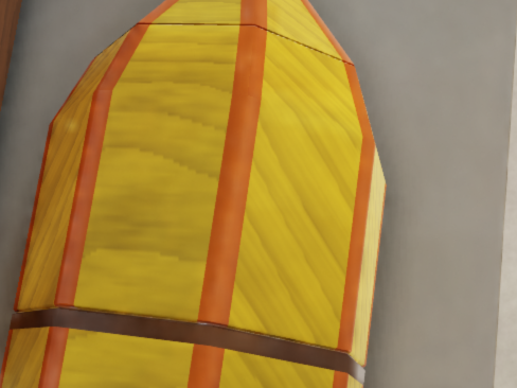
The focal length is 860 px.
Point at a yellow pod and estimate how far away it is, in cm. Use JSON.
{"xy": [152, 172], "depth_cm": 10.1}
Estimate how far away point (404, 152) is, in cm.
14.2
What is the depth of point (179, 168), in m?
0.101
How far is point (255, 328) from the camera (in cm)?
9.8
